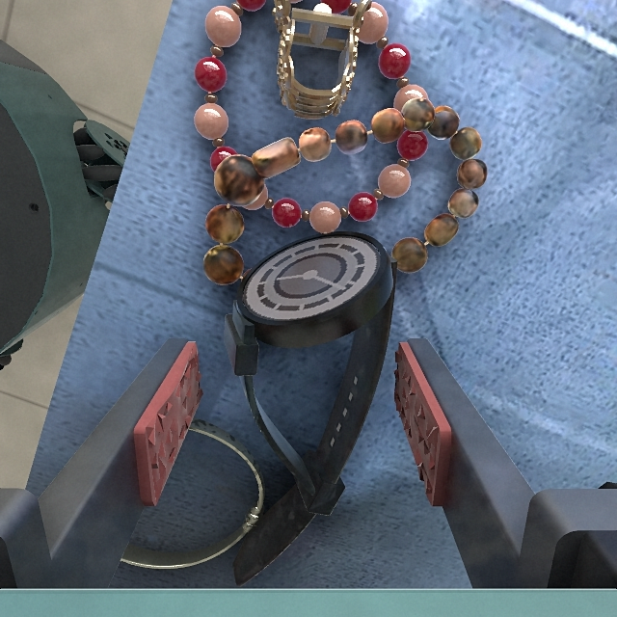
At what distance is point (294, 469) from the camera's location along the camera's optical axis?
13.0 cm

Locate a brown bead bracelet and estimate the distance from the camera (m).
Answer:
(237, 180), 0.107 m

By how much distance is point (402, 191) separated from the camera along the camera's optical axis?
11.9 cm

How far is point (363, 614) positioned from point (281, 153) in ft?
0.30

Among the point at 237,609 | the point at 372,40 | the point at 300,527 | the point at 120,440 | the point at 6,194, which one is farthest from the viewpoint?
the point at 6,194

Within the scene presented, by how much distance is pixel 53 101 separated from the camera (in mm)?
675

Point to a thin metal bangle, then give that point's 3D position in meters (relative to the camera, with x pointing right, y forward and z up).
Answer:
(161,559), at (-0.050, 0.161, -0.085)

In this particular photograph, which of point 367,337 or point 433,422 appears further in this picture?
point 367,337

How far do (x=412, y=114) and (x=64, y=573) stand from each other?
10.4 centimetres

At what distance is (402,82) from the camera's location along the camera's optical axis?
0.11 metres

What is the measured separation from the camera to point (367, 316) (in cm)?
10.1

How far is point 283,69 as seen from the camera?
0.329 feet

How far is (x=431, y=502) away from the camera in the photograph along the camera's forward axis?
3.45 inches

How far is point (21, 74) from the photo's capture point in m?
0.64

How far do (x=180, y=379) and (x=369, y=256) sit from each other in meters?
0.05

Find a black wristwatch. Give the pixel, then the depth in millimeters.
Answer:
(309, 299), 104 millimeters

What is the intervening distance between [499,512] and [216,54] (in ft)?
0.36

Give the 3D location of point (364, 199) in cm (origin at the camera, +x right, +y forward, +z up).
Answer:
(1.4, 11.9, 2.7)

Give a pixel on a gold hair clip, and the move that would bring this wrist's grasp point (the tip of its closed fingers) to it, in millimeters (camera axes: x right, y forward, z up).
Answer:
(292, 97), offset (-1, -14, 64)

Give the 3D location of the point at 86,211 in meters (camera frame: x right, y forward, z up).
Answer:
(-0.321, 0.685, 0.140)

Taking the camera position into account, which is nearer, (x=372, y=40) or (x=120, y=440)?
(x=120, y=440)
